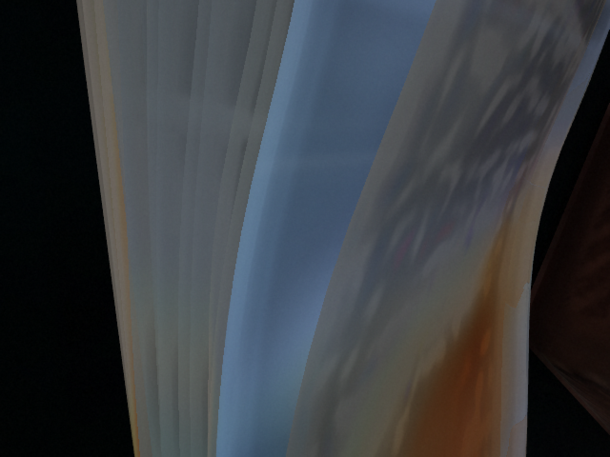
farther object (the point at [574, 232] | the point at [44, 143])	point at [574, 232]
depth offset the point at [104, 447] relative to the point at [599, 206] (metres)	-0.123
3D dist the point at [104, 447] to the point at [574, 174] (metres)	0.250
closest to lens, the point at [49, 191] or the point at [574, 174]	point at [49, 191]
